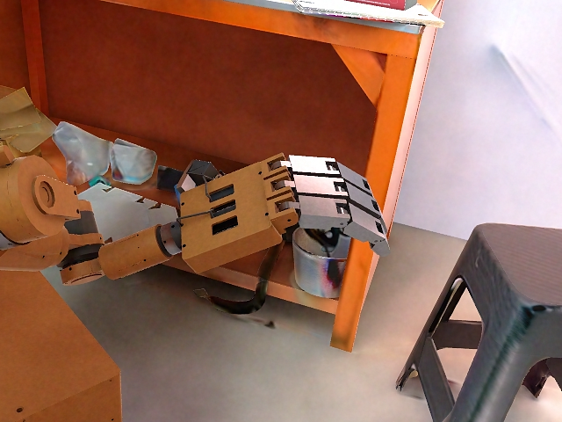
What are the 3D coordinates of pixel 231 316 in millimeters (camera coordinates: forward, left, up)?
(1662, 139, -293)

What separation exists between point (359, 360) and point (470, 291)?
472mm

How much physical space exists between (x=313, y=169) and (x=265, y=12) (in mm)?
605

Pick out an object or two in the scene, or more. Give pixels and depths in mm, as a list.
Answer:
- dark plastic stool (529, 293): 1044 mm
- black curved strip (236, 309): 1636 mm
- translucent plastic packet (126, 157): 1862 mm
- translucent plastic bag (80, 152): 1898 mm

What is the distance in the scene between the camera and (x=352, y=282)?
1.48m

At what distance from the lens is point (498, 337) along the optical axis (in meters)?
1.07

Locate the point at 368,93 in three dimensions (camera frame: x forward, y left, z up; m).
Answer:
(1.263, -0.185, 0.249)

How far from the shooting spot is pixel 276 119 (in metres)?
2.07

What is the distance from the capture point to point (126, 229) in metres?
1.71

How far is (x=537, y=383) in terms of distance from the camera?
1482 mm

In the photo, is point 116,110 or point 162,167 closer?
point 162,167

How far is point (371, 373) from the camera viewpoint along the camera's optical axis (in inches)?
59.98

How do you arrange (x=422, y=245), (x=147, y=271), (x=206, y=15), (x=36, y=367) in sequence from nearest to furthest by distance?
(x=36, y=367)
(x=206, y=15)
(x=147, y=271)
(x=422, y=245)

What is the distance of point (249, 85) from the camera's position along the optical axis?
2.05 metres

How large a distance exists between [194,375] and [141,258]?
749 mm

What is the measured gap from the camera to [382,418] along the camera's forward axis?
1.40m

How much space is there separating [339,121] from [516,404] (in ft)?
3.33

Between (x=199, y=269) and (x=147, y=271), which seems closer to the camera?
(x=199, y=269)
